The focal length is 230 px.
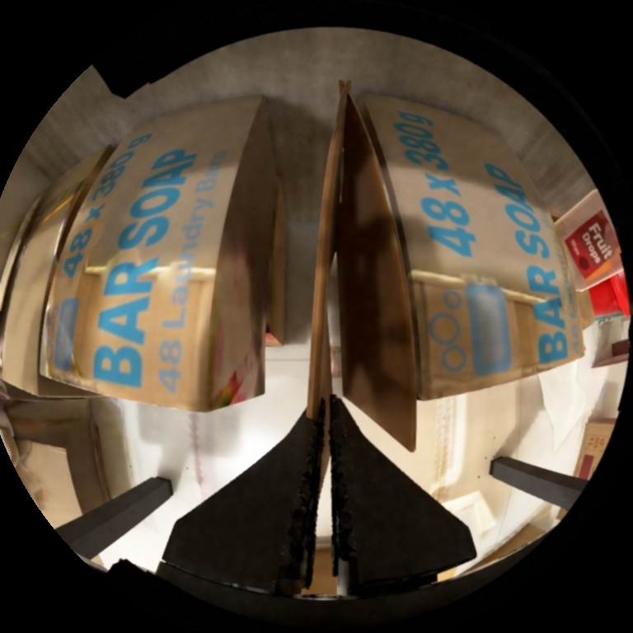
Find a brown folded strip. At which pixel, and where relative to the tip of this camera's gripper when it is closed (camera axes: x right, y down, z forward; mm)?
(359,218), offset (36, -131, 106)

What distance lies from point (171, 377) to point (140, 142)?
0.266m

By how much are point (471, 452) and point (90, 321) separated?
62.2 centimetres

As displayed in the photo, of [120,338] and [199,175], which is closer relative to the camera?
[120,338]

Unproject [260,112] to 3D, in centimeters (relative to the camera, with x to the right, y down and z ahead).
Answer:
(-5.9, -21.4, 17.3)

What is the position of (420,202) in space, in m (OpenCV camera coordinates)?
(0.072, -0.079, 0.137)

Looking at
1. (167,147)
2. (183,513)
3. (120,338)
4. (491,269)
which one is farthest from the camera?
(183,513)

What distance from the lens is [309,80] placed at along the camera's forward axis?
0.170 m

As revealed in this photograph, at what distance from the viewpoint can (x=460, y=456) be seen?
361 millimetres

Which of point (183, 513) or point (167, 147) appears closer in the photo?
point (167, 147)

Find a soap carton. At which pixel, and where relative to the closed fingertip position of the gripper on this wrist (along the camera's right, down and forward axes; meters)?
[175,240], offset (-0.094, -0.088, 0.028)

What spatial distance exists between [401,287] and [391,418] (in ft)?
0.287

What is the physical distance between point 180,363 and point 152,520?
589mm

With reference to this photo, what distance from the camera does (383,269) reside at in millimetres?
143

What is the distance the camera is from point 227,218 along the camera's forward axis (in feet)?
0.428

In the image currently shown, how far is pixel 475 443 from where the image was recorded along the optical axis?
0.366 m

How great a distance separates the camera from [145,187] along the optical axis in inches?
5.35

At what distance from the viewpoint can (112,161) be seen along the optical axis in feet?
0.491

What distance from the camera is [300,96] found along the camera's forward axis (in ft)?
0.636
